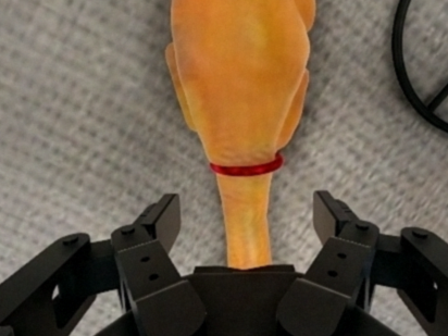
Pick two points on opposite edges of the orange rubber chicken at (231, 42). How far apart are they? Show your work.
Actual span: about 6.7 cm
Edge pixels: (172, 39), (309, 48)
Apparent span = sqrt((309 - 172)^2 + (48 - 39)^2) = 137 px
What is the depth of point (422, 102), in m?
0.166
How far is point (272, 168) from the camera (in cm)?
14.0
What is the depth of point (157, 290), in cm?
6.5
